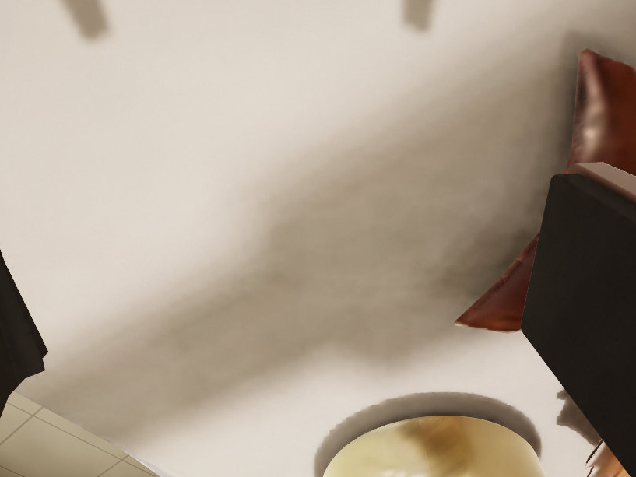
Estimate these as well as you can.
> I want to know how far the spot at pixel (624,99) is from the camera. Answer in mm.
124
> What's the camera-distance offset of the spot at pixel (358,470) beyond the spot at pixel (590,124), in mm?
80
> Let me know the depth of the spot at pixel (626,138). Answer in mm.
127
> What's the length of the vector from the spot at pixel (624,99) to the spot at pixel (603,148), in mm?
12
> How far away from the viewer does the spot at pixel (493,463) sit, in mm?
196
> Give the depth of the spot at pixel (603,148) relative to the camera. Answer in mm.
128
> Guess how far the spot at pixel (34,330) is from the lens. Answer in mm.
67
